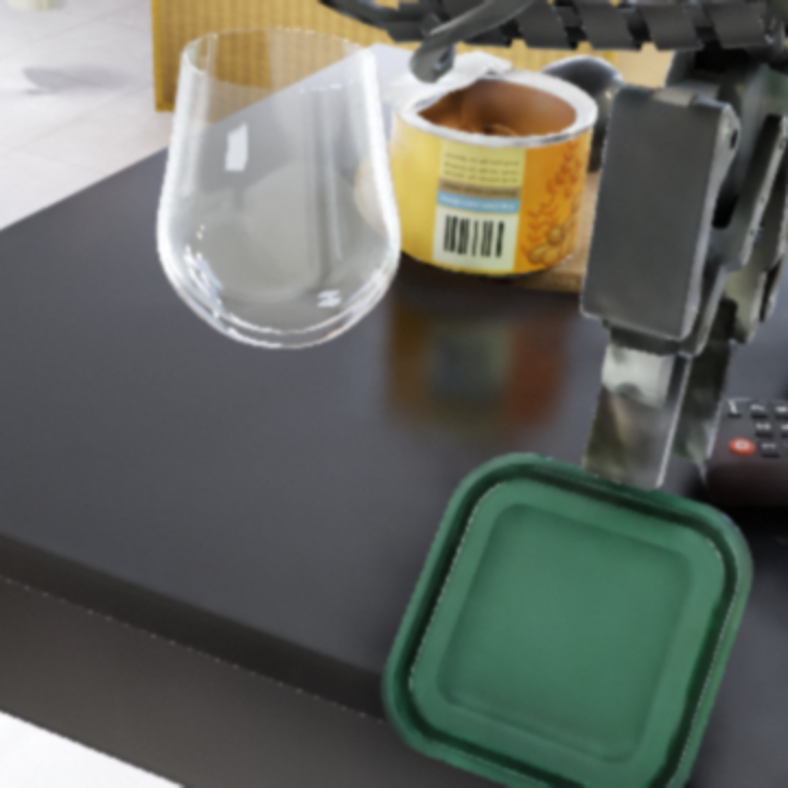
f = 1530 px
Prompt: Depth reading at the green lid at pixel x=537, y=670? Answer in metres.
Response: I'd estimate 0.422 metres.

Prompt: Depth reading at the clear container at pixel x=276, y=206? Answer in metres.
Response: I'd estimate 0.538 metres.

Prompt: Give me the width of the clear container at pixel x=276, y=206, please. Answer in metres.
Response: That'd be about 0.083 metres.

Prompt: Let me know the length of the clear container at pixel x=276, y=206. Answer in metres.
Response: Around 0.122 metres long.

